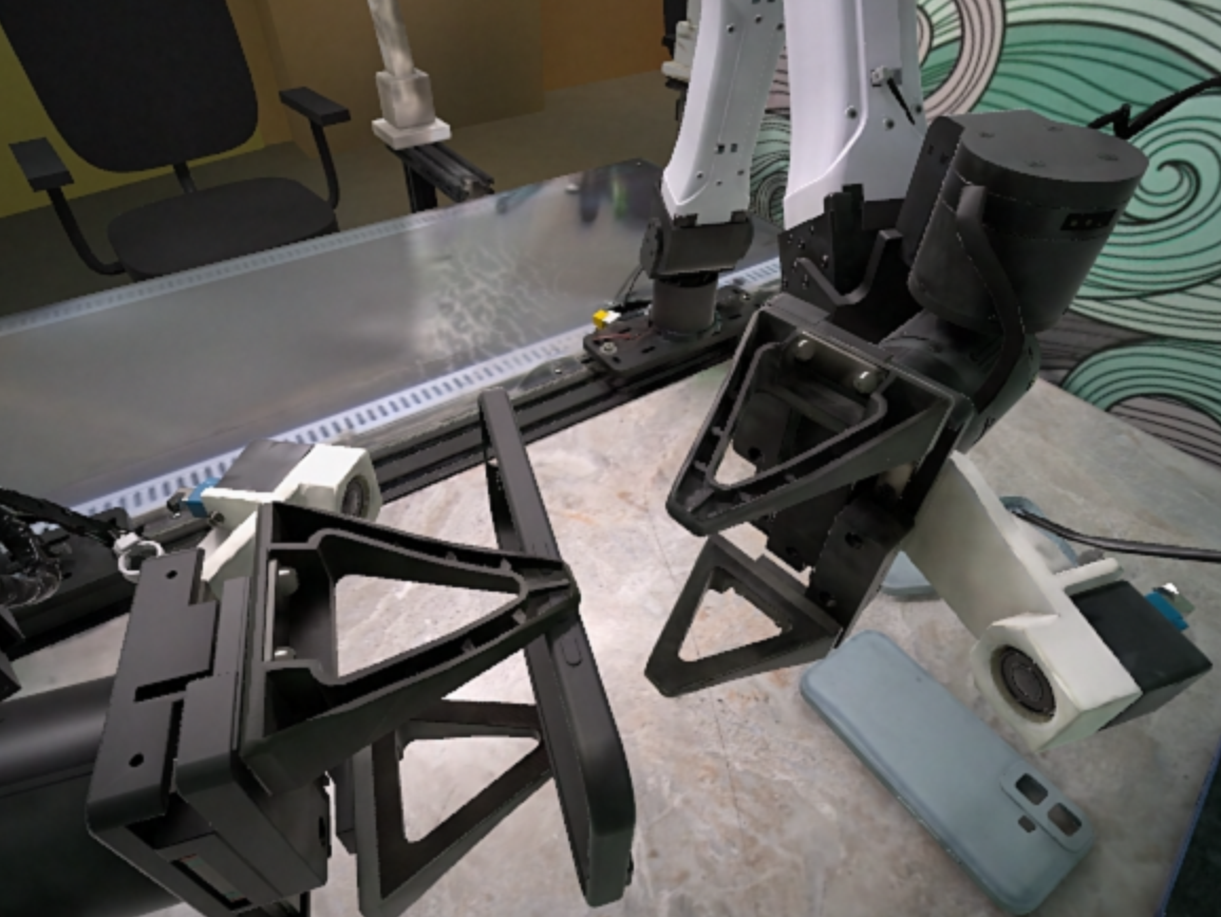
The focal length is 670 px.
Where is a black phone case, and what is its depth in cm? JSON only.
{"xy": [596, 801], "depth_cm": 13.6}
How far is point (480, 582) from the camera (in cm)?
16.9
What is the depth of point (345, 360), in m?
0.693
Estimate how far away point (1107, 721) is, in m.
0.189
